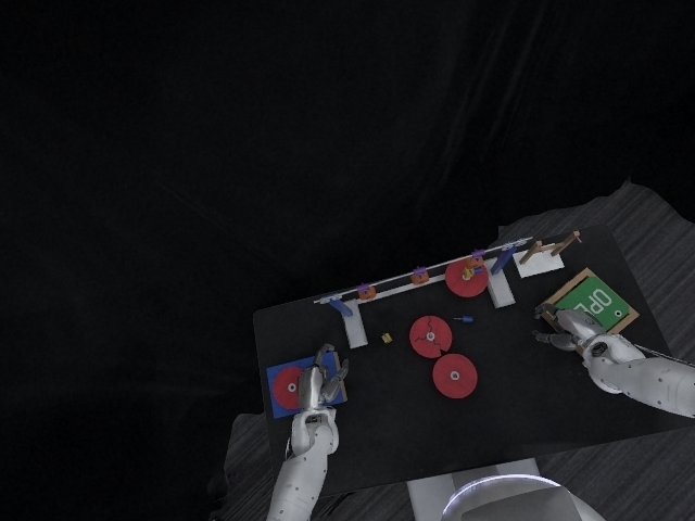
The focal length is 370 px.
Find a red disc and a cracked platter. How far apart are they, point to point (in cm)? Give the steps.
Red disc: at (455, 367), depth ≈ 108.8 cm
Cracked platter: at (439, 340), depth ≈ 111.8 cm
Offset across the image ≈ 8.3 cm
Depth offset = 111.8 - 108.8 = 3.0 cm
Total distance = √(offset across the image² + depth offset²) = √(8.3² + 3.0²) = 8.8 cm
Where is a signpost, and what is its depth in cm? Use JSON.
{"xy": [548, 258], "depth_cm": 115.6}
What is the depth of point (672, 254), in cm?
178.1
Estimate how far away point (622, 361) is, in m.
0.803
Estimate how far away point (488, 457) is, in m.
1.052
